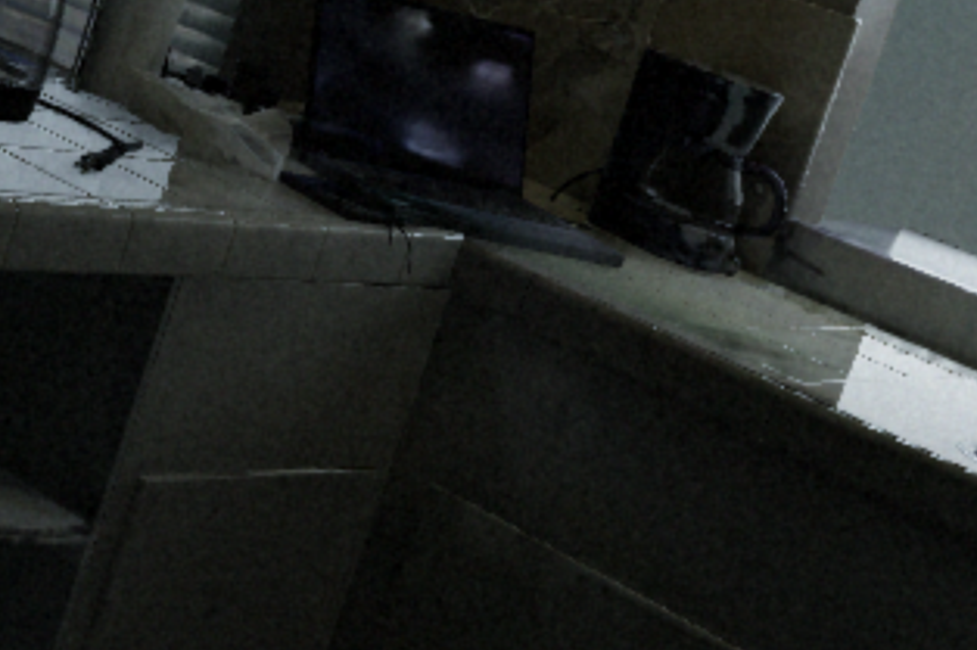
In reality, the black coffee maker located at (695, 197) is 0.23 metres wide.
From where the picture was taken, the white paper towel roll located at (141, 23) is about 2.66 metres away.
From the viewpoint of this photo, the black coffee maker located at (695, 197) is 2.81 metres away.
